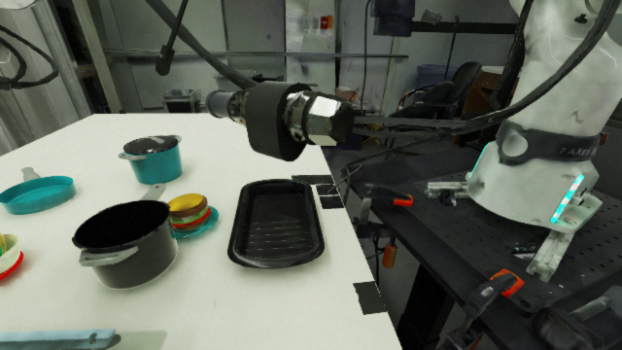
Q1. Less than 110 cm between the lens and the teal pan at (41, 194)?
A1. Yes.

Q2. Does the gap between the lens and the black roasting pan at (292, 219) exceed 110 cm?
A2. No.

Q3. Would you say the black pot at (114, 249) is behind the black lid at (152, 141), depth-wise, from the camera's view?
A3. No.

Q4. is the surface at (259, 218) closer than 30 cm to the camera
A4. No.

